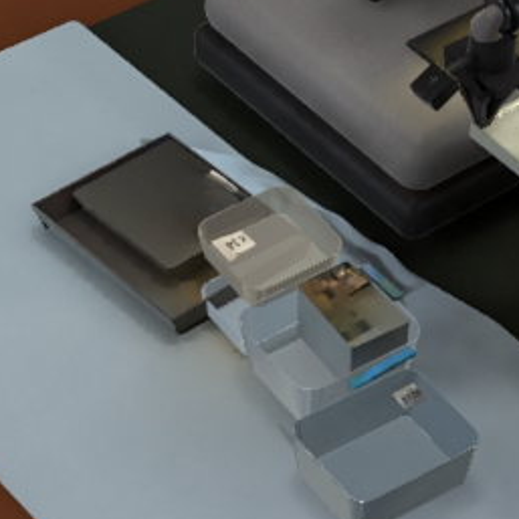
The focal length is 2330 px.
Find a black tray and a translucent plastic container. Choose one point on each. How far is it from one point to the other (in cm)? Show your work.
Black tray: pixel (101, 251), depth ≈ 306.0 cm
Translucent plastic container: pixel (251, 255), depth ≈ 302.0 cm
Gap across the image ≈ 20.0 cm
Depth gap = 306.0 - 302.0 = 4.0 cm
Distance = √(gap across the image² + depth gap²) = √(20.0² + 4.0²) = 20.4 cm
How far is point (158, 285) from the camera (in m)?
3.02
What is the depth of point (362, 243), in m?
3.12
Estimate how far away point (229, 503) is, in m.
2.78
